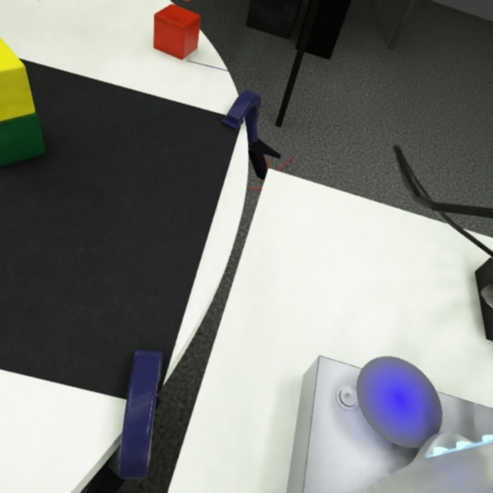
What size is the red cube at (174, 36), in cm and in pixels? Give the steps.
Physical size ≈ 7.0 cm
Endpoints: (173, 56), (178, 6)
Size in the image = sqrt((178 - 173)^2 + (56 - 6)^2) = 50 px
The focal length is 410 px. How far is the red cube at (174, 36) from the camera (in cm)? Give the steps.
Depth = focal length * physical size / size in the image = 410 * 7.0 / 50 = 57.4 cm
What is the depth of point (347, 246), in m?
0.435
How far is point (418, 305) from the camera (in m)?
0.405
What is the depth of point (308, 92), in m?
2.124
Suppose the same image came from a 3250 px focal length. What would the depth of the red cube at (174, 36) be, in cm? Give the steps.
Depth = focal length * physical size / size in the image = 3250 * 7.0 / 50 = 455.0 cm
